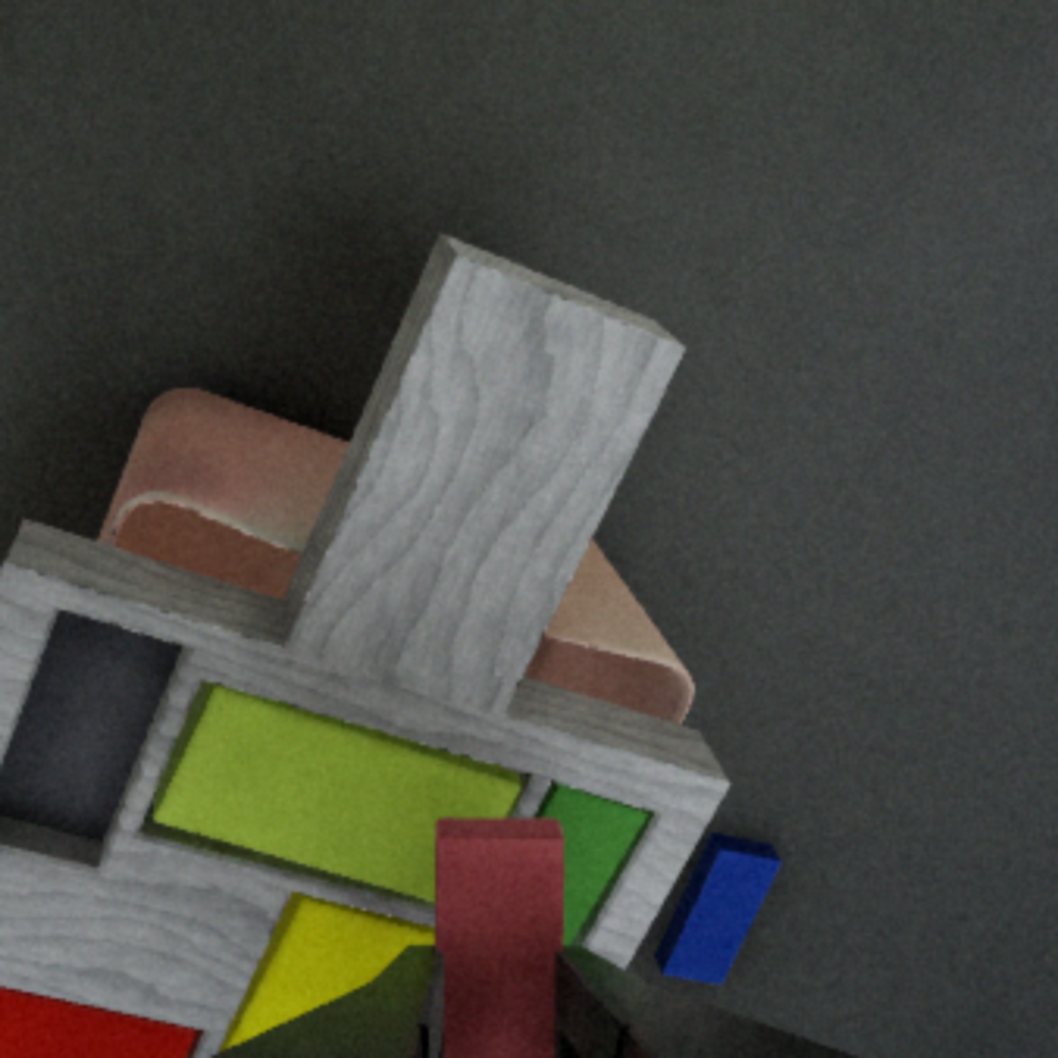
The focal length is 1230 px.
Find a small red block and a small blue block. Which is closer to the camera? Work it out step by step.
Small red block: at (1, 1034), depth ~ 22.0 cm
Small blue block: at (721, 931), depth ~ 33.5 cm
Compare the depths: 22.0 < 33.5
Closer to the camera: small red block
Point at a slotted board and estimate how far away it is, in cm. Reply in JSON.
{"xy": [39, 859], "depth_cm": 20.7}
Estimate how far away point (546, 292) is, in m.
0.186
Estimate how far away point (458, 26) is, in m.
0.254
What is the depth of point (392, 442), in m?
0.191
